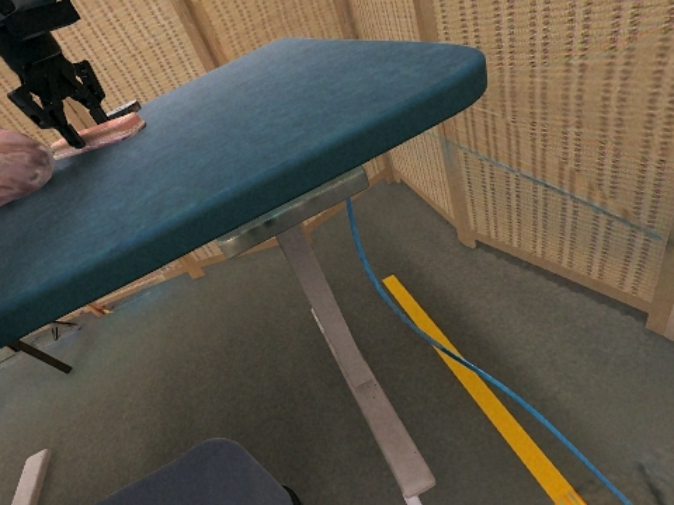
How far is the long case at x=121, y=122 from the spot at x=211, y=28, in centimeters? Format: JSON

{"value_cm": 71.9}

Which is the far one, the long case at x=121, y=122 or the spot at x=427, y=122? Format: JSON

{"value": "long case at x=121, y=122"}

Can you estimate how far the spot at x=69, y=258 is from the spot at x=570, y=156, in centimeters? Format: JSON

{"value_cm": 86.9}

